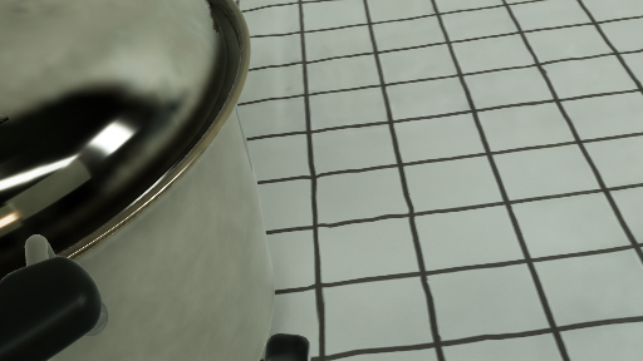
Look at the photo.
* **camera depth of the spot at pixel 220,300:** 10.0 inches.
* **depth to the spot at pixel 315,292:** 13.1 inches.
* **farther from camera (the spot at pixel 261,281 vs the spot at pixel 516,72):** The spot at pixel 516,72.
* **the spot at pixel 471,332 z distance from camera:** 12.0 inches.
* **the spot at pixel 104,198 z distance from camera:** 7.7 inches.
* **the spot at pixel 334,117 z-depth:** 17.0 inches.
